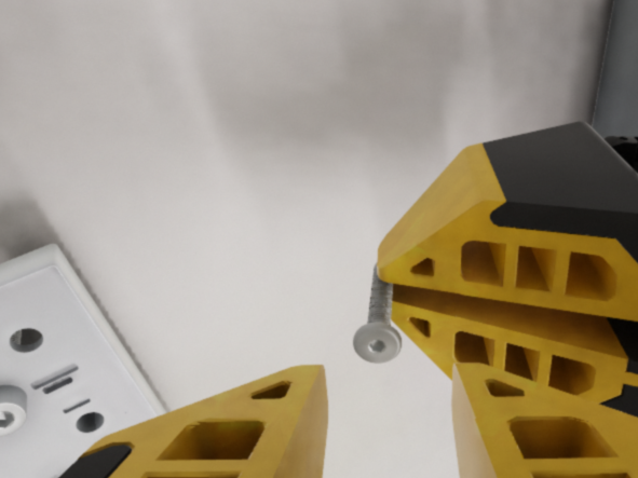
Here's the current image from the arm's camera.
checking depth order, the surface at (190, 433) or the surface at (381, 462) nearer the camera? surface at (190, 433)
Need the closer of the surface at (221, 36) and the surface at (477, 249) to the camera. surface at (477, 249)
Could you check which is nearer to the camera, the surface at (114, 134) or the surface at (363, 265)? surface at (114, 134)
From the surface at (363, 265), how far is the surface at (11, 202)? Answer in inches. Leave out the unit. 5.7
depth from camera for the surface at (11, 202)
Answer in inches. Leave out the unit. 8.0
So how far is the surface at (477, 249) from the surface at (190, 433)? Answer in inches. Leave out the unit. 3.3
